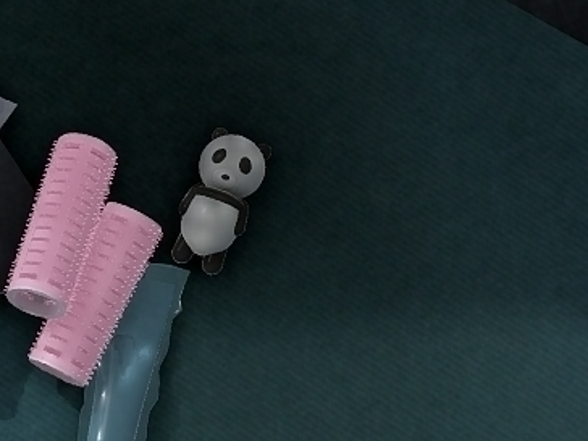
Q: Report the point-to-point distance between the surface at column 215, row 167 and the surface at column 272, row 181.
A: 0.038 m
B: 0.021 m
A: A: 0.038 m
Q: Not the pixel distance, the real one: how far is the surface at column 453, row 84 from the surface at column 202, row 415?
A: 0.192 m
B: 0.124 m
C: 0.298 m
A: A: 0.192 m
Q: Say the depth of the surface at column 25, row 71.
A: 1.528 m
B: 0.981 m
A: B: 0.981 m
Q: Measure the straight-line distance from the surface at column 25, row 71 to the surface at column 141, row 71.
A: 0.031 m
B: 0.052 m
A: B: 0.052 m
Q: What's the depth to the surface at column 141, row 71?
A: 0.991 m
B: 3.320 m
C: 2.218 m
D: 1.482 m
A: A: 0.991 m
